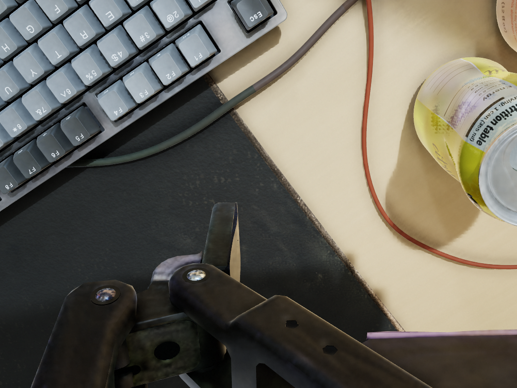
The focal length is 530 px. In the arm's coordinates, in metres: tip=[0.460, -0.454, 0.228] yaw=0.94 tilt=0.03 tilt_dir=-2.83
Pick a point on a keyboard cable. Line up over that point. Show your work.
Keyboard cable: pixel (195, 128)
Where the gripper would land: (326, 88)
Offset right in the picture ≈ -0.084 m
Offset up in the picture ≈ -0.023 m
Picture right, in the arm's axes = (cos(yaw), sin(yaw)) = (cos(0.94), sin(0.94)) = (0.590, 0.808)
Picture up, in the arm's axes = (-sin(yaw), cos(yaw)) = (-0.808, 0.590)
Move = offset right × picture right + offset up × picture up = -0.084 × (0.590, 0.808) + (-0.023) × (-0.808, 0.590) = (-0.031, -0.081) m
Target = tip + move = (0.460, -0.454) + (-0.031, -0.081) = (0.429, -0.535) m
Length of the move = √((-0.031)² + (-0.081)²) = 0.087 m
Lined up to begin with (within 0.02 m)? 0.087 ≥ 0.02, so no
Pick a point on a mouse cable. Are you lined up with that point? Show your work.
Mouse cable: pixel (370, 24)
Where the gripper would land: (326, 88)
Offset right in the picture ≈ 0.024 m
Offset up in the picture ≈ 0.038 m
Picture right, in the arm's axes = (cos(yaw), sin(yaw)) = (cos(0.94), sin(0.94)) = (0.590, 0.808)
Picture up, in the arm's axes = (-sin(yaw), cos(yaw)) = (-0.808, 0.590)
Move = offset right × picture right + offset up × picture up = 0.024 × (0.590, 0.808) + 0.038 × (-0.808, 0.590) = (-0.017, 0.042) m
Target = tip + move = (0.460, -0.454) + (-0.017, 0.042) = (0.443, -0.412) m
Length of the move = √((-0.017)² + 0.042²) = 0.045 m
Lined up (within 0.02 m)? 0.045 ≥ 0.02, so no
